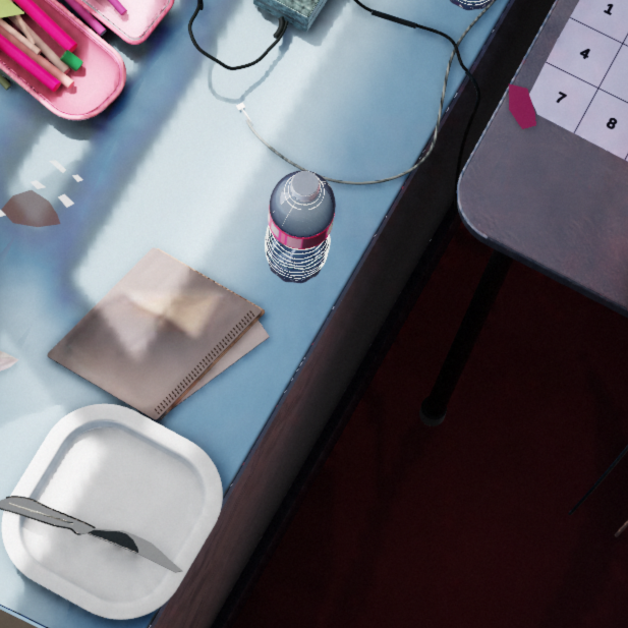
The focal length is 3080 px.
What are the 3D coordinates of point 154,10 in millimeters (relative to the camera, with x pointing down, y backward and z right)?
(-318, -3224, -167)

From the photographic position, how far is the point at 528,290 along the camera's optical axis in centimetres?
388.7

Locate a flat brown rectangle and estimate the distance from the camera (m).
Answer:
[155,305], 3.130 m

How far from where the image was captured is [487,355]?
12.644ft

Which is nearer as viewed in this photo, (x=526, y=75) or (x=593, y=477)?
(x=526, y=75)

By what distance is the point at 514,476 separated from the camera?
149.63 inches

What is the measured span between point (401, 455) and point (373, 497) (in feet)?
0.213

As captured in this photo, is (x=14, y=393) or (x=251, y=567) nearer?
(x=14, y=393)

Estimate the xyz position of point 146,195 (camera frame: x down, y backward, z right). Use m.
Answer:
(-0.122, -3.179, -0.174)

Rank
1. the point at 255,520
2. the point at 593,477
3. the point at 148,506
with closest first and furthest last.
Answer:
the point at 148,506
the point at 255,520
the point at 593,477

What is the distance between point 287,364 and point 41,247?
28.1 cm

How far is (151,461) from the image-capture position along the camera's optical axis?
3.076 m

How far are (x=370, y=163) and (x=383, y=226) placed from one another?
6.7 centimetres

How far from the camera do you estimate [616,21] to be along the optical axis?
3.233 metres

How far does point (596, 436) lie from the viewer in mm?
3825

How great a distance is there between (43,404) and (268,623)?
71.9 centimetres

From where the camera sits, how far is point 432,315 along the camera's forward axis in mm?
3869

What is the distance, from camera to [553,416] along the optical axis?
150.81 inches
